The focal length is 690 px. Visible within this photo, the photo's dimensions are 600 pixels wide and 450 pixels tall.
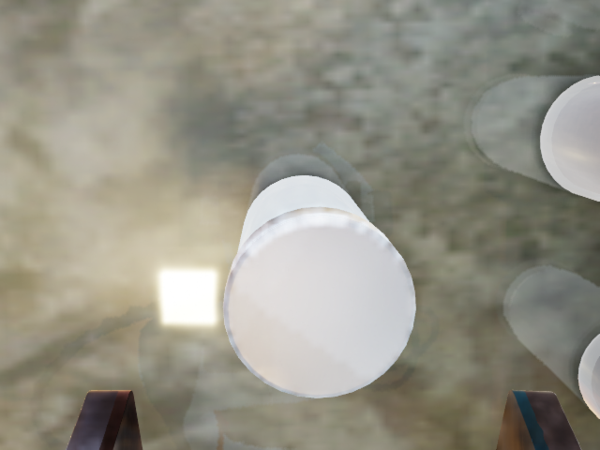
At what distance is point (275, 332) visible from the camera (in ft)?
0.518

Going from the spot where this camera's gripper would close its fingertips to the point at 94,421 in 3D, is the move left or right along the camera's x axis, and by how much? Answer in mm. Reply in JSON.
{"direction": "left", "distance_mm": 36}

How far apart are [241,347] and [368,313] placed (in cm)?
3.0

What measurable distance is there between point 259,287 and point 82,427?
0.186 feet

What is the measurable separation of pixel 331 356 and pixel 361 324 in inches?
0.40

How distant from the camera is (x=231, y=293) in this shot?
15.6 cm

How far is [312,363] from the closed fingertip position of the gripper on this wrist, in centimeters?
3.3

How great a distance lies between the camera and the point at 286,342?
6.24 inches

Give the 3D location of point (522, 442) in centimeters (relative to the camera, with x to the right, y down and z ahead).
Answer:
(3.6, 3.5, 11.0)

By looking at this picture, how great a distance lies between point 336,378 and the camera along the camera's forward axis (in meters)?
0.161

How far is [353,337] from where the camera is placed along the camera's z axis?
0.521 feet

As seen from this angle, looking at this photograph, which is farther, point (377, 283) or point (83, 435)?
point (377, 283)

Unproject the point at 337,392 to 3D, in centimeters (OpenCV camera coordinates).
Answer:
(0.9, 3.9, 16.1)

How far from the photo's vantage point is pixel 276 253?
15.4 centimetres

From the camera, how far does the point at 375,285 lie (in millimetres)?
157

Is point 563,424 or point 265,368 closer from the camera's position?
point 563,424

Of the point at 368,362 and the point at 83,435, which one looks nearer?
the point at 83,435

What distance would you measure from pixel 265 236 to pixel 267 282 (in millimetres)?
11

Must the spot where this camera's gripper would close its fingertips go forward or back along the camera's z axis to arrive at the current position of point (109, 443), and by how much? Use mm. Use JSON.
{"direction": "back", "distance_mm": 22}

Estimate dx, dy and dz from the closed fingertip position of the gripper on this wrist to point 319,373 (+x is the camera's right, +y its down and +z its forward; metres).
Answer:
(0.001, 0.002, 0.033)

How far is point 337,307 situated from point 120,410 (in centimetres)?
6.1

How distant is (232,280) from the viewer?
0.509 feet

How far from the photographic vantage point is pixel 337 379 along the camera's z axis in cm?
16.1

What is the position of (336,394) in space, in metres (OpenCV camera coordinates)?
(0.008, 0.040, 0.162)
